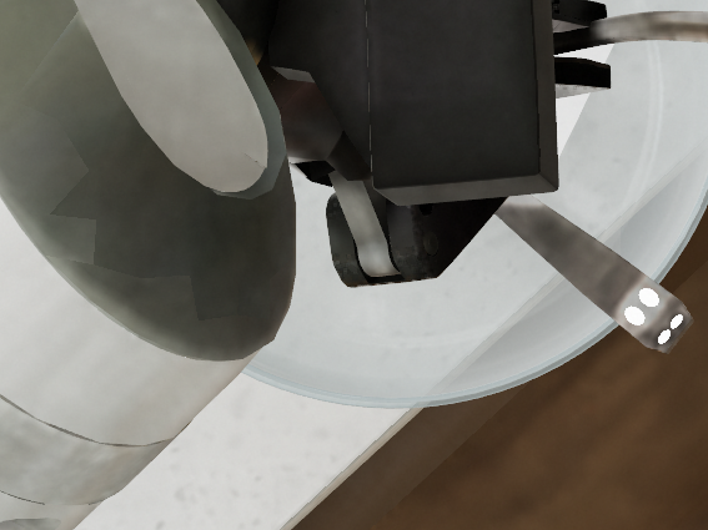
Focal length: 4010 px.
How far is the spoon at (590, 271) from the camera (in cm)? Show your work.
Actual size ≈ 1.4 cm
Opposite edges: (577, 289), (609, 248)
Size in the image = sqrt((609 - 577)^2 + (289 - 248)^2) = 52 px
Distance = focal length * actual size / size in the image = 4010 * 1.4 / 52 = 108.0 cm
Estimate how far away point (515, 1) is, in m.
0.847
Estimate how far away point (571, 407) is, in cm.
202.2
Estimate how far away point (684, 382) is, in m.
2.022
